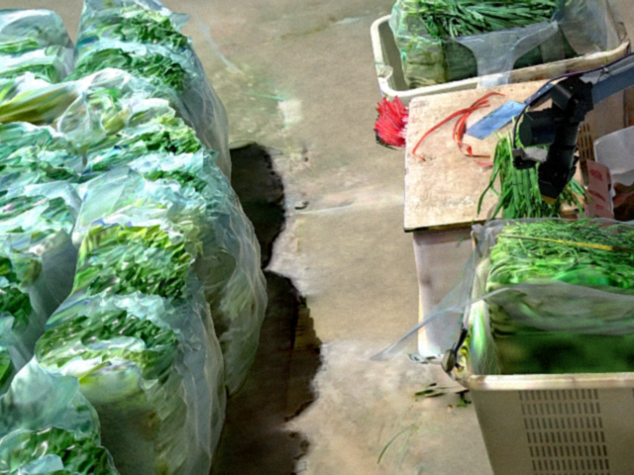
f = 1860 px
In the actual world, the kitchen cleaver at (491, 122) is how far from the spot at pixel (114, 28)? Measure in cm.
Approx. 110 centimetres.
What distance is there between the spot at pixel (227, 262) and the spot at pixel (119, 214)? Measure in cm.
Approx. 30 centimetres.
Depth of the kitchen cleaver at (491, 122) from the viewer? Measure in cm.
Approx. 468 centimetres.
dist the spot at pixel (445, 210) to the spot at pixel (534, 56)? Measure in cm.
Approx. 72 centimetres.
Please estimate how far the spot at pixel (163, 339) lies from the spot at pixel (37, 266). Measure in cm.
Approx. 50 centimetres.
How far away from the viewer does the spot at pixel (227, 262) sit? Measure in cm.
Approx. 444 centimetres.
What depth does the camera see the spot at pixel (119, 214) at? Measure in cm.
Approx. 431 centimetres.
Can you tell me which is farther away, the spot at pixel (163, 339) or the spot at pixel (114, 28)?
The spot at pixel (114, 28).
